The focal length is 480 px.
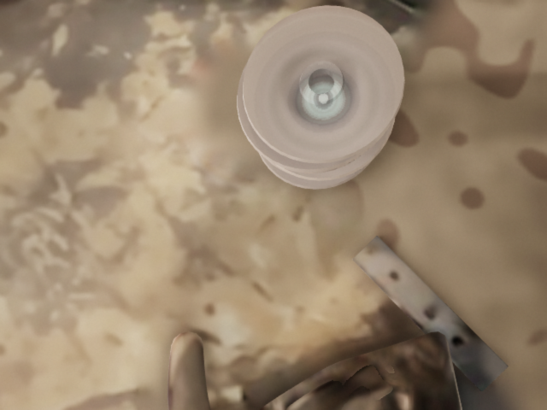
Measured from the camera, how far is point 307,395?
1.100 feet

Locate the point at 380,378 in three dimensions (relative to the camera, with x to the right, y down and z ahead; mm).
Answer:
(73, 119, 327)

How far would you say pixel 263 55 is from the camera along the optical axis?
0.31 metres

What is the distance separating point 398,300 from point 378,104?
0.479 feet

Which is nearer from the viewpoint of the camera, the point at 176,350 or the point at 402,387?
the point at 402,387

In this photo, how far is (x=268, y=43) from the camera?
307 millimetres

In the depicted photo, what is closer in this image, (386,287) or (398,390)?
(398,390)

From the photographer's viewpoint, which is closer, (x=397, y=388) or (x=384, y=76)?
(x=384, y=76)

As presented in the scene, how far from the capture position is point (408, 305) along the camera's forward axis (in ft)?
1.14

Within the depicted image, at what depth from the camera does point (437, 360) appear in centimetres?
32.7

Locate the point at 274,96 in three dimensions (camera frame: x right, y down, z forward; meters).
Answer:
(0.001, -0.069, 0.301)

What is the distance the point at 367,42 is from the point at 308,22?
40 mm

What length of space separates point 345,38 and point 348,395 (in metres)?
0.23

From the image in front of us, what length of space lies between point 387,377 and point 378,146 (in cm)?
15.8

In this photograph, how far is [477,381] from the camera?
33.6 centimetres

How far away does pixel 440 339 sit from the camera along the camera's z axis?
0.33 metres

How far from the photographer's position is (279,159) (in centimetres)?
30.7

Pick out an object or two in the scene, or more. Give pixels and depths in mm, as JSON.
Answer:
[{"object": "pale round disc", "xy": [314, 115], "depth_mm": 300}, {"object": "perforated steel flat bar", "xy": [466, 359], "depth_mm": 339}]
